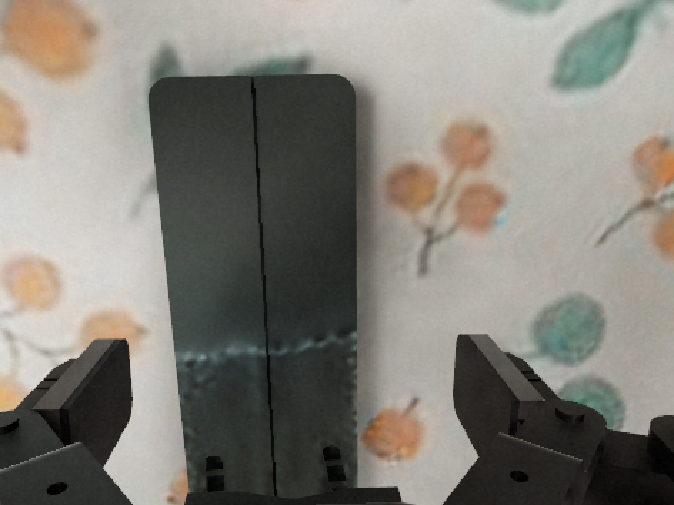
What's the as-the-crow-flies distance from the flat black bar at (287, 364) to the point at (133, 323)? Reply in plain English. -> Around 2.2 inches.
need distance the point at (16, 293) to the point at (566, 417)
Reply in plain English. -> Around 6.9 inches, point to point.
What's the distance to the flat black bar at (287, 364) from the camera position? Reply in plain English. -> The depth is 7.6 inches.
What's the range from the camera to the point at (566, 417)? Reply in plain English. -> It's about 3.9 inches away.
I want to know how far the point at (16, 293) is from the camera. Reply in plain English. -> 7.5 inches or so.
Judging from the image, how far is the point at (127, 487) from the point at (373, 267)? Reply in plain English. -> Roughly 5.0 inches in a straight line.
